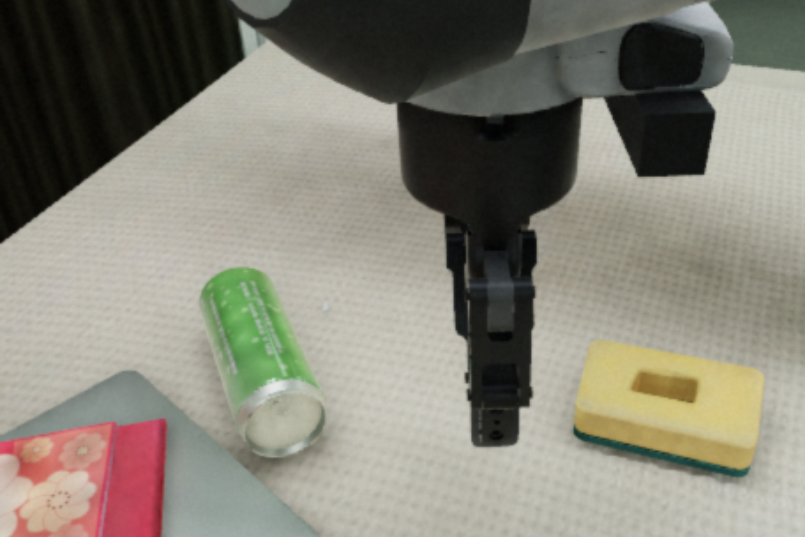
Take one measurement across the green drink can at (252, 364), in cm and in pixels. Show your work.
Actual size ≈ 5.4 cm
Endpoints: (220, 378), (300, 344)
Size in pixels = √((300 − 220)² + (378 − 344)²) = 87 px
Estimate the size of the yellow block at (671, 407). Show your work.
Actual size ≈ 10.8 cm
Endpoints: (579, 389), (758, 425)
Size in pixels = √((758 − 579)² + (425 − 389)²) = 183 px
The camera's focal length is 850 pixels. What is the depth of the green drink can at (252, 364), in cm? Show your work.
Distance = focal length × actual size / size in pixels = 850 × 5.4 / 87 = 52.8 cm
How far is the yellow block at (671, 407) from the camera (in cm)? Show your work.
Distance = focal length × actual size / size in pixels = 850 × 10.8 / 183 = 50.2 cm
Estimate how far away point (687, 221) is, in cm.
73.5
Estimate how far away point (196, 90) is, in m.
1.24
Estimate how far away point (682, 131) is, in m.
0.30
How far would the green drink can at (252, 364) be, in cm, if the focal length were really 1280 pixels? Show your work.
Distance = focal length × actual size / size in pixels = 1280 × 5.4 / 87 = 79.4 cm
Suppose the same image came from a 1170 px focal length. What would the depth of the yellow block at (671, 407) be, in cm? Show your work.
Distance = focal length × actual size / size in pixels = 1170 × 10.8 / 183 = 69.0 cm
